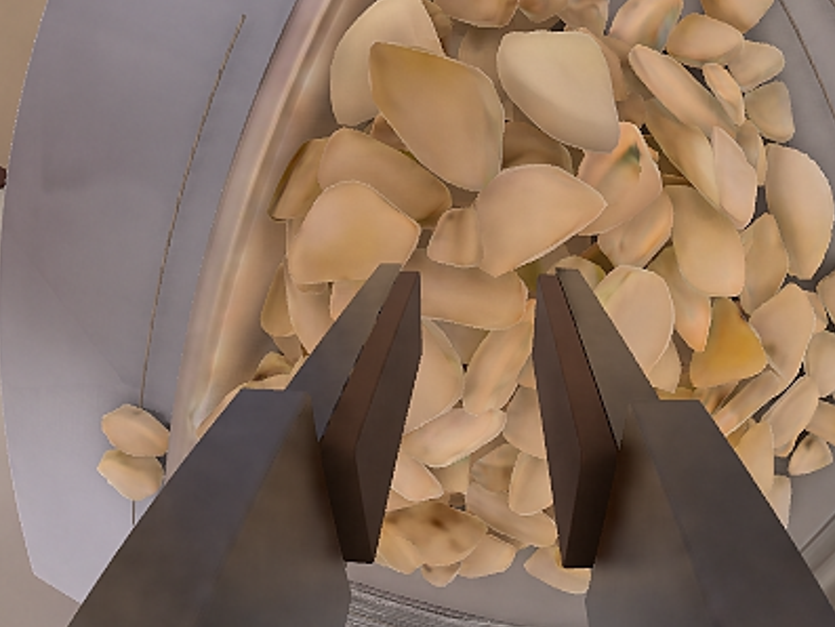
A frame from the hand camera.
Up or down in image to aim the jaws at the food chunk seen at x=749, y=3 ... up
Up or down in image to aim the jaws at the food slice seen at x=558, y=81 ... up
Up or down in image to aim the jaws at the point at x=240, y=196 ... up
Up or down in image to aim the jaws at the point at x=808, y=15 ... up
